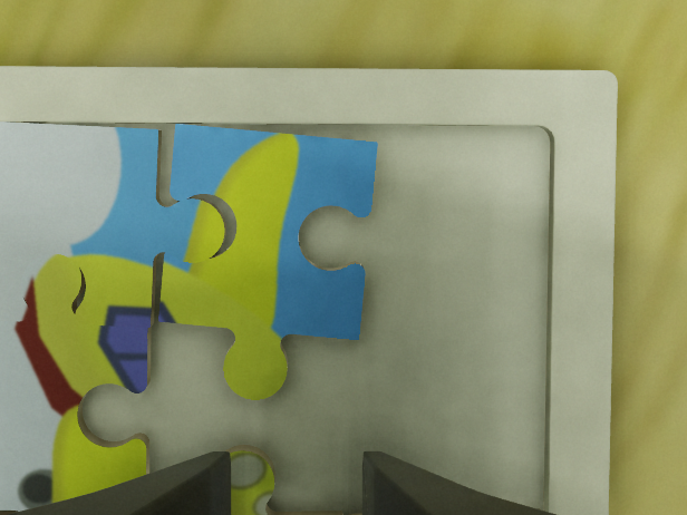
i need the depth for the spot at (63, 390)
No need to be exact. The spot at (63, 390) sits about 9 centimeters away.
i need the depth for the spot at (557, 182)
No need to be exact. The spot at (557, 182) sits about 9 centimeters away.
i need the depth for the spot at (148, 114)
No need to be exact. The spot at (148, 114) sits about 9 centimeters away.
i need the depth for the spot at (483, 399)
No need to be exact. The spot at (483, 399) sits about 10 centimeters away.
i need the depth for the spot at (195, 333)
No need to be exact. The spot at (195, 333) sits about 10 centimeters away.
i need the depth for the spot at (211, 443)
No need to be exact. The spot at (211, 443) sits about 10 centimeters away.
